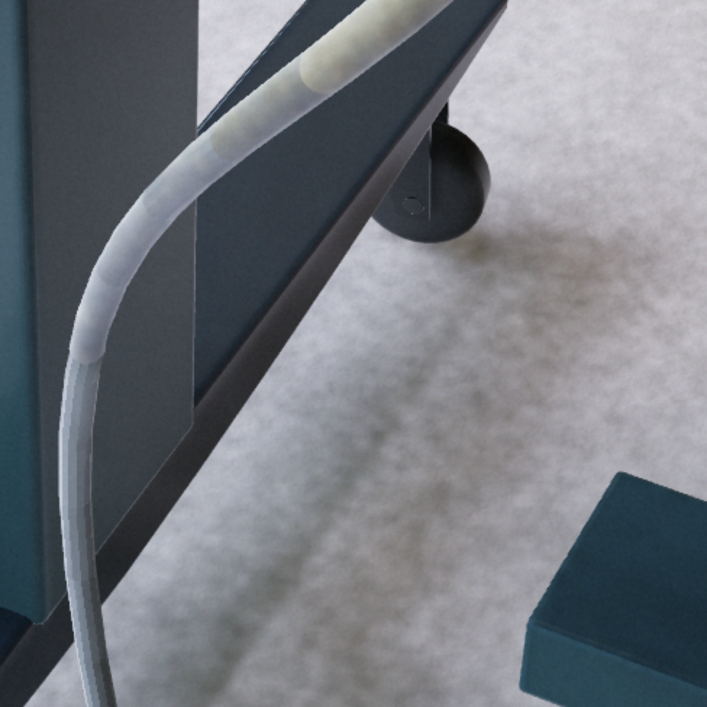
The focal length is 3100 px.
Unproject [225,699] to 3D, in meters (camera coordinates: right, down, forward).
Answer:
(-0.044, 0.118, 1.056)

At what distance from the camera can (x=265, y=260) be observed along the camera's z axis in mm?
1050

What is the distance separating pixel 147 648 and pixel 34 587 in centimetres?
16.2

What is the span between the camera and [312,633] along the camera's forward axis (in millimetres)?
1080

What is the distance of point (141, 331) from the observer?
3.020 feet

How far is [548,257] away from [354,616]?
0.21m

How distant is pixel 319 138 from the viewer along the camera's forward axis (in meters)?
1.10

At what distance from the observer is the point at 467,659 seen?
1.07m

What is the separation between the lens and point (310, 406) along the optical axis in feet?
3.81

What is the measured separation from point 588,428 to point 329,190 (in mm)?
152

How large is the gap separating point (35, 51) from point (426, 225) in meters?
0.45

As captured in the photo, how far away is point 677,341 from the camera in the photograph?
119.9 cm

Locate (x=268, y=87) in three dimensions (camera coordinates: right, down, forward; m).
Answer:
(-0.008, -0.025, 0.296)

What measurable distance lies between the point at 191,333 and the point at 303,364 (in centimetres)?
22.0

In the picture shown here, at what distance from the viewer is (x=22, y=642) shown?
0.92 meters

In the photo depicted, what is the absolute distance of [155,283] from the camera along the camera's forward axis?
3.014ft

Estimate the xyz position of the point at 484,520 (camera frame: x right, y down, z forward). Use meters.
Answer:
(0.047, 0.061, 1.124)
